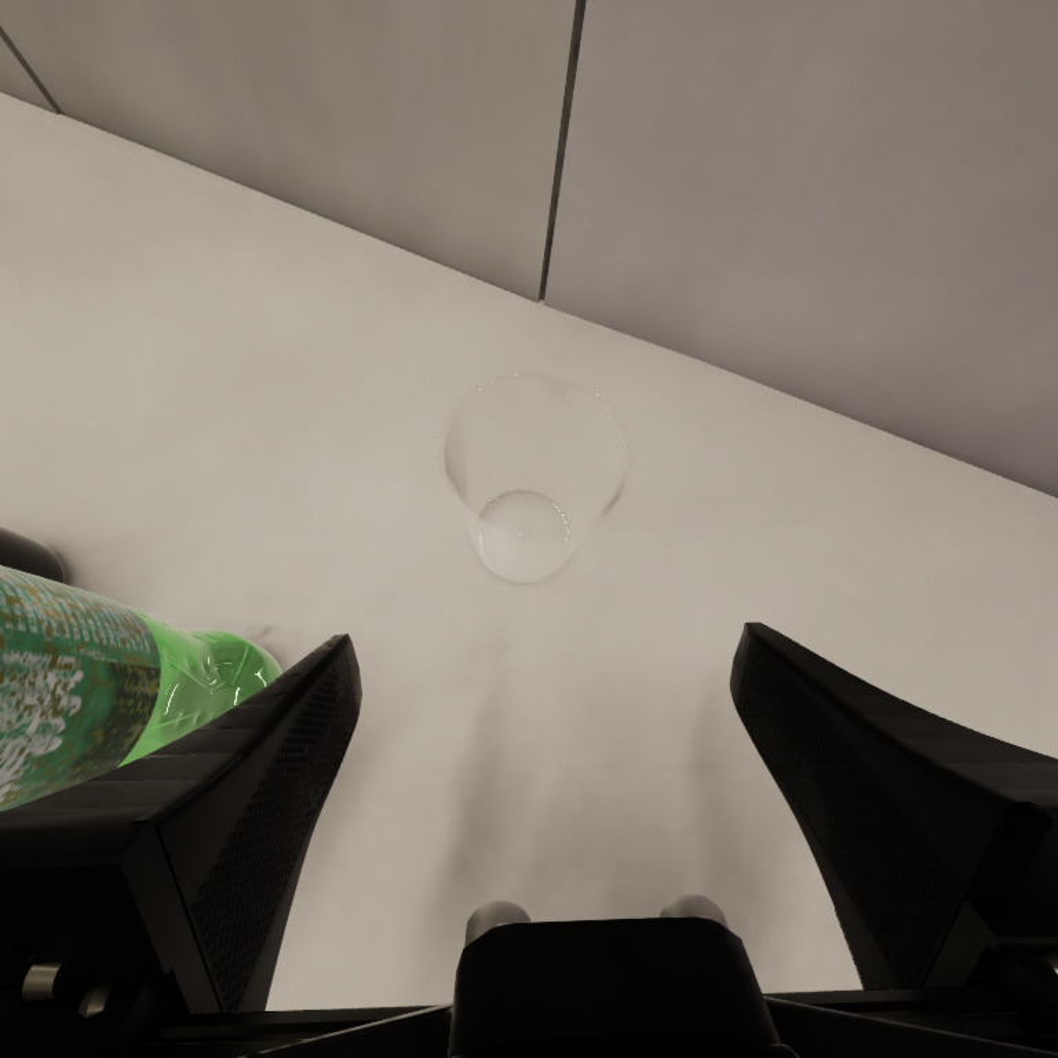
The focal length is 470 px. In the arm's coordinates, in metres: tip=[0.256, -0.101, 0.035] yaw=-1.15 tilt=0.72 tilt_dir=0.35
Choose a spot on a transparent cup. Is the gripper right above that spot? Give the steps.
Transparent cup: at (525, 502)
Going straight down, the gripper lands at: (521, 682)
Error right in the picture ≈ 0.003 m
Error up in the picture ≈ 0.098 m
Picture right, in the arm's axes = (cos(yaw), sin(yaw)) = (cos(-1.15), sin(-1.15)) = (0.408, -0.913)
Picture up, in the arm's axes = (-sin(yaw), cos(yaw)) = (0.913, 0.408)
Move = error right × picture right + error up × picture up = 0.003 × (0.408, -0.913) + 0.098 × (0.913, 0.408) = (0.091, 0.037) m
New position = tip + move = (0.256, -0.101) + (0.091, 0.037) = (0.347, -0.064) m
Length of the move = √(0.091² + 0.037²) = 0.098 m
Lined up (within 0.02 m)? 0.098 ≥ 0.02, so no
